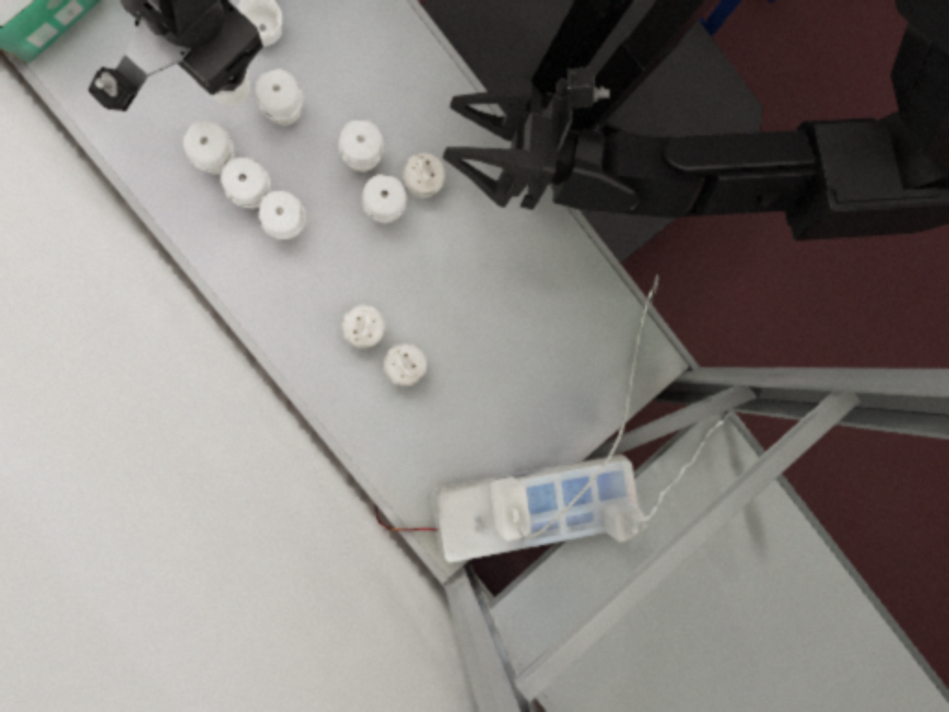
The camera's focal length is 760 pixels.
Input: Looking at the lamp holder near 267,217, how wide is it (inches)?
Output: Somewhere near 1.9 inches.
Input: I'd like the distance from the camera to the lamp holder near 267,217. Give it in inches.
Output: The lamp holder near 267,217 sits about 32.0 inches away.
